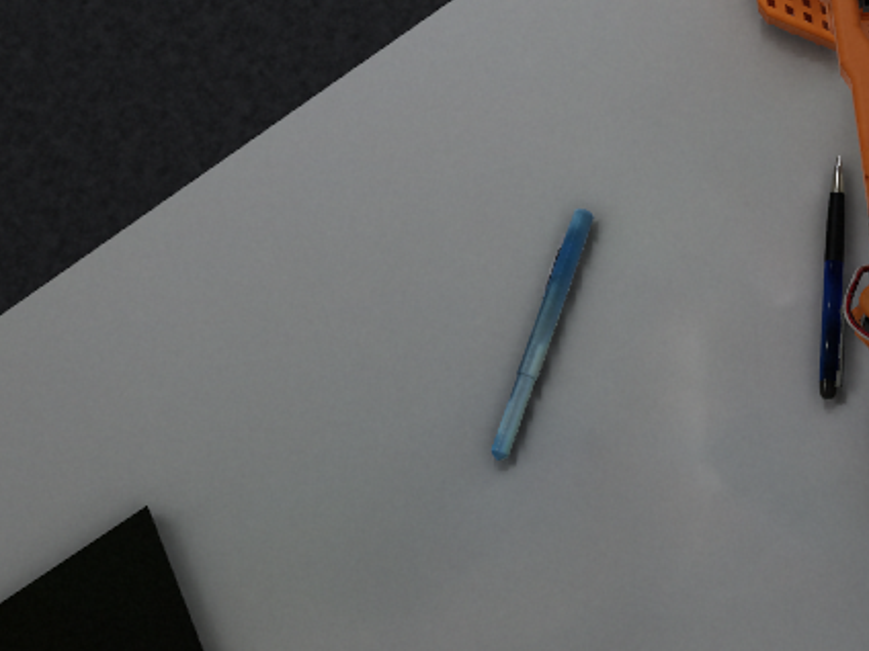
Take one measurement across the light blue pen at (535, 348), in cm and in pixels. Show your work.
Real span ~ 14.6 cm
Endpoints: (496, 460), (584, 209)
Span in the image = sqrt((584 - 496)**2 + (460 - 209)**2) = 266 px
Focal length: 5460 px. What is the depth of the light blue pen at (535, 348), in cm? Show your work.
Distance = focal length * real span / span in the image = 5460 * 14.6 / 266 = 299.7 cm
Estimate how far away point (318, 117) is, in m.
2.982
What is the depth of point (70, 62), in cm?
375.4
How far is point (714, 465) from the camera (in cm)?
292.6
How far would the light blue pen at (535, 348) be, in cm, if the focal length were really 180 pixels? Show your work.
Distance = focal length * real span / span in the image = 180 * 14.6 / 266 = 9.9 cm
